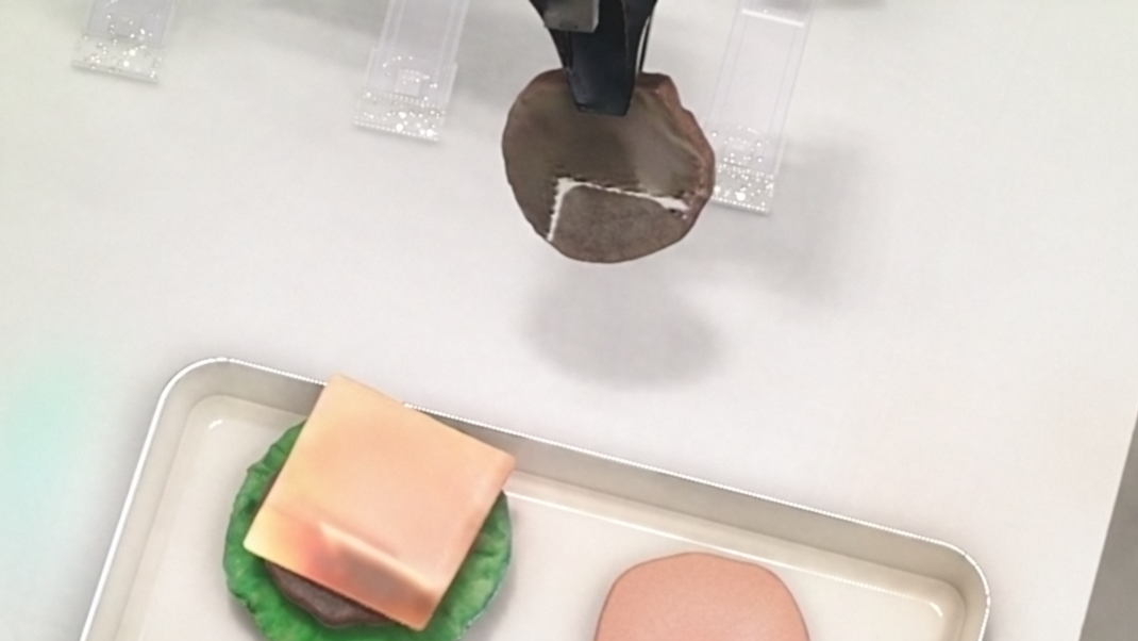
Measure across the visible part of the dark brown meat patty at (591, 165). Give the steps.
Actual size ≈ 8.8 cm
Edges: (504, 163), (715, 169)
Apparent size = √((715 - 504)² + (169 - 163)²) = 211 px
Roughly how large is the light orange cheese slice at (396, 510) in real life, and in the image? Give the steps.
Actual size ≈ 8.5 cm
Edges: (288, 458), (470, 546)
Apparent size = √((470 - 288)² + (546 - 458)²) = 202 px
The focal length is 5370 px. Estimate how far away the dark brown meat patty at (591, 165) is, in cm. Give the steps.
Depth = focal length × actual size / apparent size = 5370 × 8.8 / 211 = 224.0 cm
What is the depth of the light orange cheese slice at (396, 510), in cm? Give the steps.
Depth = focal length × actual size / apparent size = 5370 × 8.5 / 202 = 226.0 cm
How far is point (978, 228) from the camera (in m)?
2.326
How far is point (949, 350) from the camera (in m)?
2.307
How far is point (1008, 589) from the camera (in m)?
2.270
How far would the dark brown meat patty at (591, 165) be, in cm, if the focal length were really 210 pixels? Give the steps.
Depth = focal length × actual size / apparent size = 210 × 8.8 / 211 = 8.8 cm
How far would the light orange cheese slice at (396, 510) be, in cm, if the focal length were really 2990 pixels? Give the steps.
Depth = focal length × actual size / apparent size = 2990 × 8.5 / 202 = 125.8 cm
